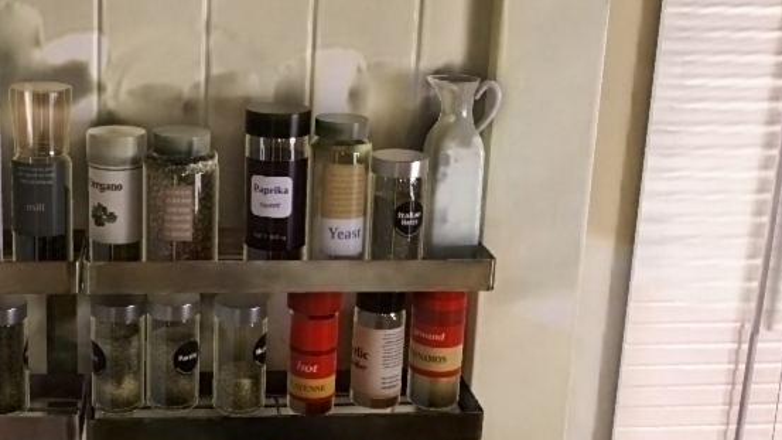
Prompt: How wide is the herb jar located at (402,184) from the gripper's point of view in cm? Number only.
Response: 4.2

Prompt: For this image, determine the depth of the garlic powder bottle located at (385,374). Measure in cm. Number only.
Response: 90.9

Prompt: Give me the direct distance from the paprika bottle located at (276,159) to the garlic powder bottle located at (385,374). Measure in cm. Number only.
Response: 20.6

Prompt: Give me the depth of the herb jar located at (402,184). Measure in cm. Number only.
Response: 83.2

Prompt: How far does the herb jar located at (402,184) extend at its longest in cm? Number only.
Response: 8.5

